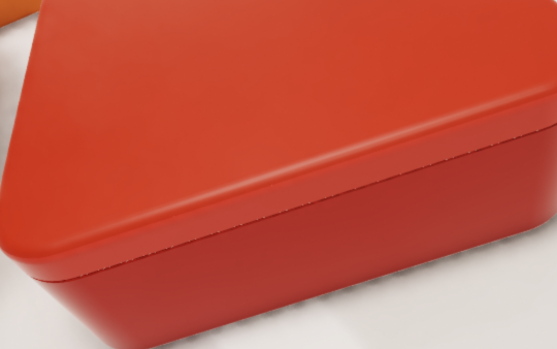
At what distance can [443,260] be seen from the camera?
0.615 ft

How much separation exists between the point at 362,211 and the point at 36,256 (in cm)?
9.1

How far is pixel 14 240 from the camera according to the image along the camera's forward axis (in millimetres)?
153

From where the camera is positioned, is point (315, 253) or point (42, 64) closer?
point (315, 253)

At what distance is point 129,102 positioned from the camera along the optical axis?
0.182 metres

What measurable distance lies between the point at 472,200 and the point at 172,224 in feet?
0.293

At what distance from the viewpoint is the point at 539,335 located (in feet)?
0.538

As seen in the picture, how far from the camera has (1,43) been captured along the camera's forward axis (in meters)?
0.375

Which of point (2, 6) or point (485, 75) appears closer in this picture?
point (485, 75)

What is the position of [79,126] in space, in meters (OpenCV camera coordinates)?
(-0.065, -0.016, 0.180)

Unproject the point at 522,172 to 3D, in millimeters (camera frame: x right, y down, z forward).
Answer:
(72, 0, 161)

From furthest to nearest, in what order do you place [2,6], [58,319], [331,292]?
[2,6], [58,319], [331,292]

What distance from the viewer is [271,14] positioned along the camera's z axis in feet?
0.639

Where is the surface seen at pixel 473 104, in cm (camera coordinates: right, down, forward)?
(5.1, -1.8, 14.3)

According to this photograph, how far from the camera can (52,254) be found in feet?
0.487

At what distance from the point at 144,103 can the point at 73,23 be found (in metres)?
0.076

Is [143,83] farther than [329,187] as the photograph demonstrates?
Yes

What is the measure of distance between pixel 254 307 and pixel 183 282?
30 millimetres

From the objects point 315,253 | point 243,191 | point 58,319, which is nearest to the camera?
point 243,191

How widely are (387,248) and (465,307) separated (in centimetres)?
3.1

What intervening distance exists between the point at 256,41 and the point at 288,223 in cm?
6.7

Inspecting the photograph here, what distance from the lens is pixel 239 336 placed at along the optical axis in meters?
0.188

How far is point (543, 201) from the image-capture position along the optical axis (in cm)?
17.4
